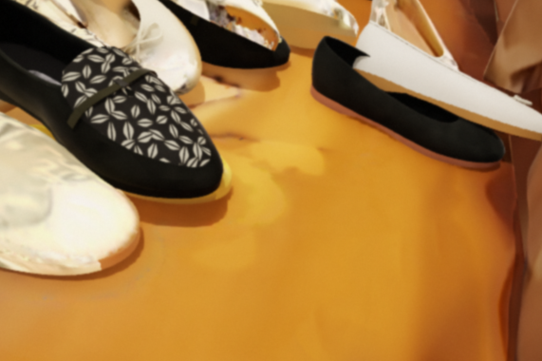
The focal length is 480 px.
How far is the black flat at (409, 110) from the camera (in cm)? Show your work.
Actual size ≈ 21.6 cm
Opposite edges: (312, 62), (502, 157)
Apparent size = √((502 − 312)² + (157 − 62)²) = 212 px
Distance = focal length × actual size / apparent size = 480 × 21.6 / 212 = 48.9 cm
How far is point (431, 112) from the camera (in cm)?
53.6
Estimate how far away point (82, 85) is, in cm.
31.9
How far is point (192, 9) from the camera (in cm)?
44.8
